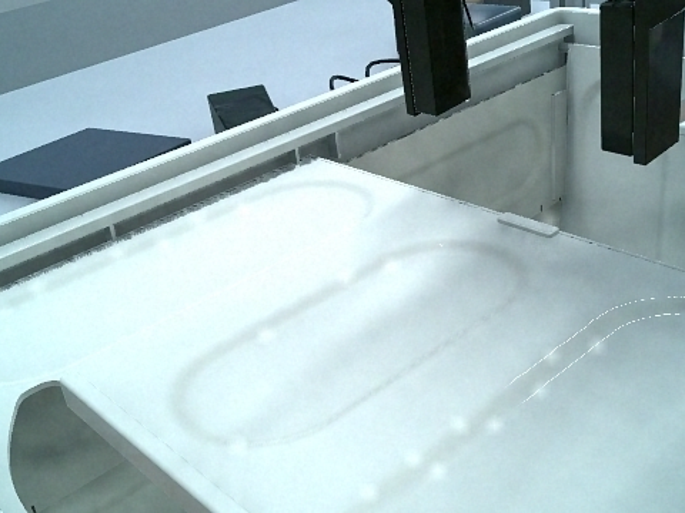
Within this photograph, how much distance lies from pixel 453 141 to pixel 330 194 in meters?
0.122

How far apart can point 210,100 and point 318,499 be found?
902 millimetres

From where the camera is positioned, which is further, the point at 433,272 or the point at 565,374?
the point at 433,272

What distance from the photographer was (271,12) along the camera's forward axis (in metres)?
1.743

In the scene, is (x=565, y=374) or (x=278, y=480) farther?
(x=565, y=374)

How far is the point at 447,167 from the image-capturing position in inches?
18.14

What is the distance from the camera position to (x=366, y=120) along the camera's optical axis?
41.5 centimetres

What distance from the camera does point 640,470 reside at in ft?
0.636

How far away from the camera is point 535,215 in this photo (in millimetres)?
541

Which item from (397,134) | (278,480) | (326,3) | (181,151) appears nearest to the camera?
(278,480)

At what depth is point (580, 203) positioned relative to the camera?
21.08 inches

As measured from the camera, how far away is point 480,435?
0.211 meters

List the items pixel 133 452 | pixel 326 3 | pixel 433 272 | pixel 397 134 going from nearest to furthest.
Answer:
pixel 133 452 → pixel 433 272 → pixel 397 134 → pixel 326 3

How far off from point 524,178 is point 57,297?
11.91 inches

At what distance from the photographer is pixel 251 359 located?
25.4cm

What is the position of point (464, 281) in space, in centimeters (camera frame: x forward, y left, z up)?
(28.0, -4.0, -0.8)

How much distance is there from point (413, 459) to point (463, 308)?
73 millimetres

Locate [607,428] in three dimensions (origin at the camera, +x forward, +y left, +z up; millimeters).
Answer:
(208, -65, -43)

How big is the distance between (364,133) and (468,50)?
0.085m

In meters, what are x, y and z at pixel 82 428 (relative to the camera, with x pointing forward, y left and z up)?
(0.353, 0.107, -0.071)

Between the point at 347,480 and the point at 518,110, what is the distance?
33.2cm

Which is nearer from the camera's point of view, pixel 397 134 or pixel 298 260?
pixel 298 260

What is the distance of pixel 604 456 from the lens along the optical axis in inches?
7.85
